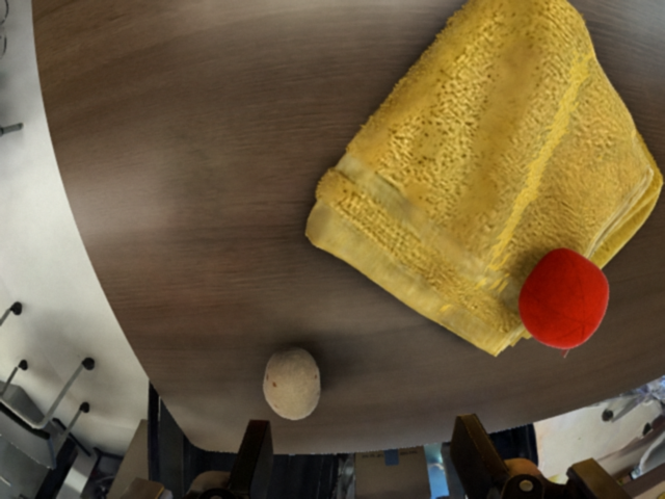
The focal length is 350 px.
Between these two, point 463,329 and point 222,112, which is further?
point 463,329

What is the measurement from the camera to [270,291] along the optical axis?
0.676ft

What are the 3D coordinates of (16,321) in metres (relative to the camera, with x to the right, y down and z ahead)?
(-1.616, 0.369, 1.217)

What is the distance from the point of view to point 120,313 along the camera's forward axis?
21.9cm

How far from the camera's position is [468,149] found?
0.485 feet

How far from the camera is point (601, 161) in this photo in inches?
5.72

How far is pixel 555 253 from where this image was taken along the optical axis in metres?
0.156

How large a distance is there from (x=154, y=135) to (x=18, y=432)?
1665mm

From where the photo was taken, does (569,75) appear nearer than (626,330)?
Yes

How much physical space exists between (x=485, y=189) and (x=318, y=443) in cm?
25.7

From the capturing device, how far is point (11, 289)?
112.3 cm

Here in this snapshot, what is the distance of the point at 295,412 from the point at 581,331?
173mm

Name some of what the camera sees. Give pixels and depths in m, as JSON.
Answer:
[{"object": "side chair", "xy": [23, 425], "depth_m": 0.835}, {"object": "red tomato", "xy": [576, 291], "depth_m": 0.138}, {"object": "yellow folded cloth", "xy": [472, 189], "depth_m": 0.156}]

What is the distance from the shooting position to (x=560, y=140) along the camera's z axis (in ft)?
0.467

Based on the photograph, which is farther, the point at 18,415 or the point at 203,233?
the point at 18,415

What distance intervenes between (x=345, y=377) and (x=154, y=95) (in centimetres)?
22.0

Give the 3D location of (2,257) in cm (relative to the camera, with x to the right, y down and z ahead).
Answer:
(-147.0, 3.5, 104.5)

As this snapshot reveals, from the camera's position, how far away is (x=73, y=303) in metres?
1.126
